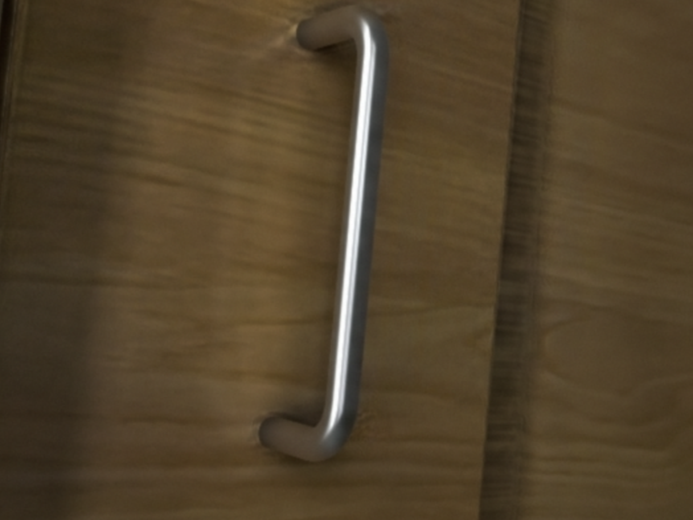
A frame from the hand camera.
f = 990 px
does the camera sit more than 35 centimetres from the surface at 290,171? Nope
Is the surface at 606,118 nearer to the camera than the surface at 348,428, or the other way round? The surface at 348,428
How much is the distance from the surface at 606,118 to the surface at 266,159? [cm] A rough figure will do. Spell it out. Fourteen centimetres
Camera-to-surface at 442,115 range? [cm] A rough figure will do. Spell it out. Twenty-eight centimetres
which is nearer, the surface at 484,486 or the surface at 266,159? The surface at 266,159
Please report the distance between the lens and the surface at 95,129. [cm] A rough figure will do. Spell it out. Twenty-two centimetres
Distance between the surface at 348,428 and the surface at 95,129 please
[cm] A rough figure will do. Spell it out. Nine centimetres
